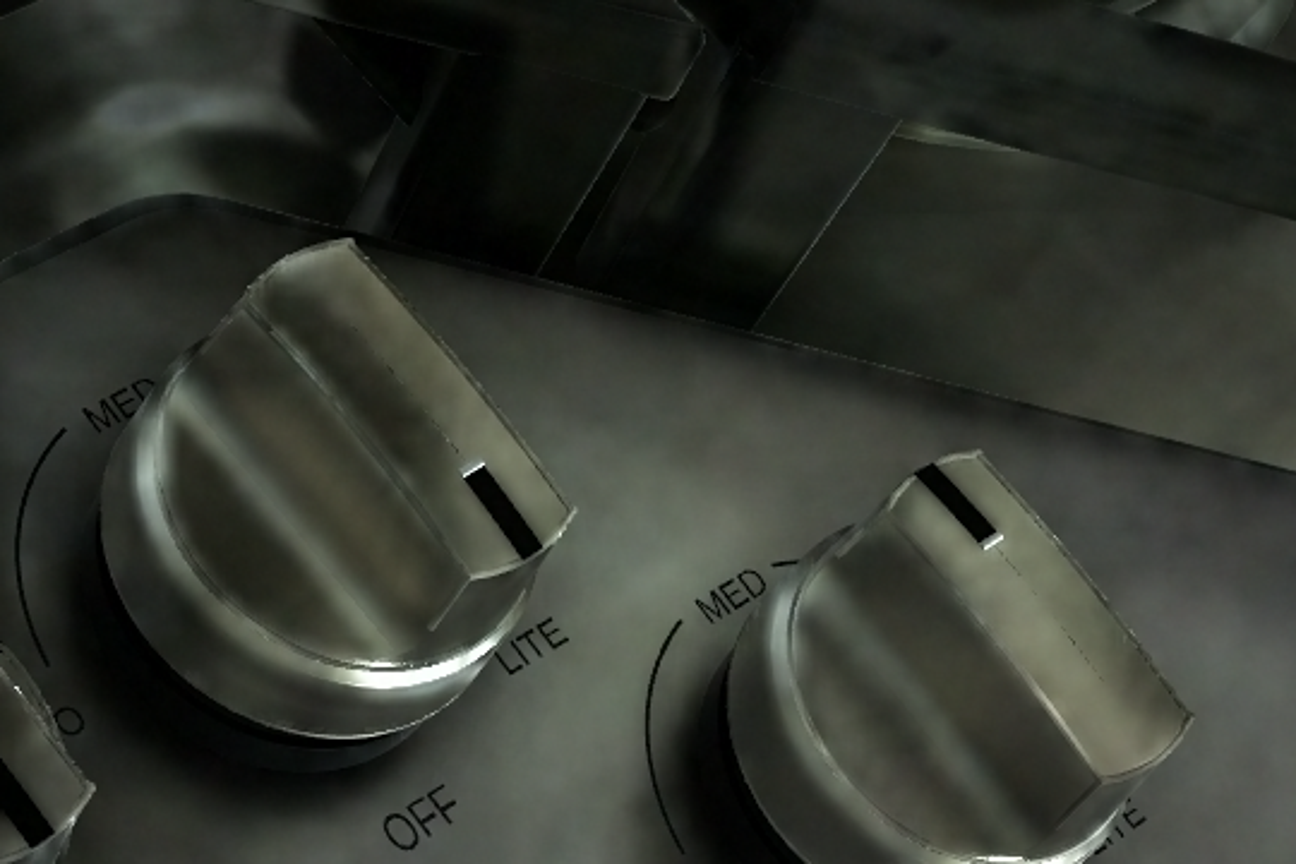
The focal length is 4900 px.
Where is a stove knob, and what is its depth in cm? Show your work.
Position in the image: (886, 740)
Opposite edges: (782, 837), (1096, 585)
Size in the image = sqrt((1096 - 782)^2 + (837 - 585)^2) = 403 px
True size ≈ 4.1 cm
Distance = focal length * true size / size in the image = 4900 * 4.1 / 403 = 49.9 cm
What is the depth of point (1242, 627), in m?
0.552
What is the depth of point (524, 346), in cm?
52.7
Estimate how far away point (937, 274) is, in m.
0.603
